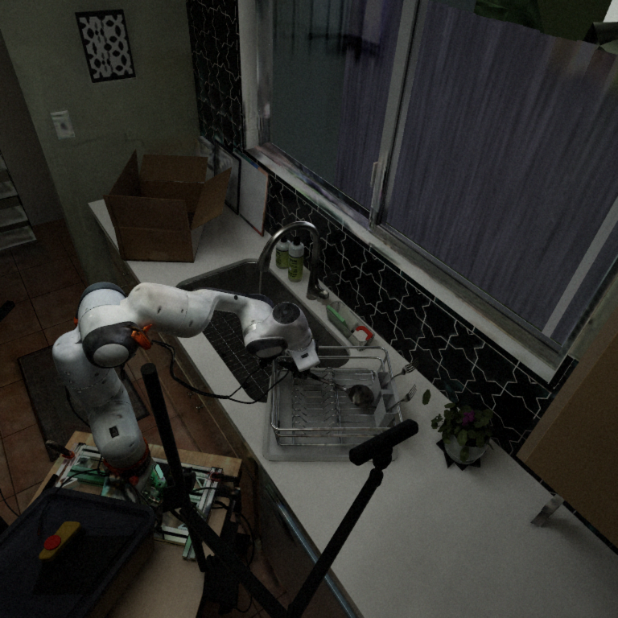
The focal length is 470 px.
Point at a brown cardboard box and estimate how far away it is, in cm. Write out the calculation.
Pixel: (173, 217)
Opposite edges: (104, 202), (220, 214)
Apparent span = sqrt((220 - 104)**2 + (214 - 202)**2) = 117 px
Physical span ~ 44.1 cm
Distance = focal length * physical span / apparent span = 470 * 44.1 / 117 = 177.2 cm
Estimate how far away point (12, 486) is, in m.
2.183
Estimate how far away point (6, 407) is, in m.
2.495
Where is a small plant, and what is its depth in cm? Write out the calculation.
Pixel: (465, 435)
Opposite edges: (452, 403), (483, 453)
Apparent span = sqrt((483 - 452)**2 + (453 - 403)**2) = 59 px
Physical span ~ 16.3 cm
Distance = focal length * physical span / apparent span = 470 * 16.3 / 59 = 129.8 cm
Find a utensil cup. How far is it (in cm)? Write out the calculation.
Pixel: (385, 402)
Opposite edges: (379, 371), (389, 422)
Apparent span = sqrt((389 - 379)**2 + (422 - 371)**2) = 52 px
Physical span ~ 16.4 cm
Distance = focal length * physical span / apparent span = 470 * 16.4 / 52 = 148.2 cm
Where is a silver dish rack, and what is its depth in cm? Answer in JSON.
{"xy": [273, 425], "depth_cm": 130.4}
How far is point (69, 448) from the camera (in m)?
1.578
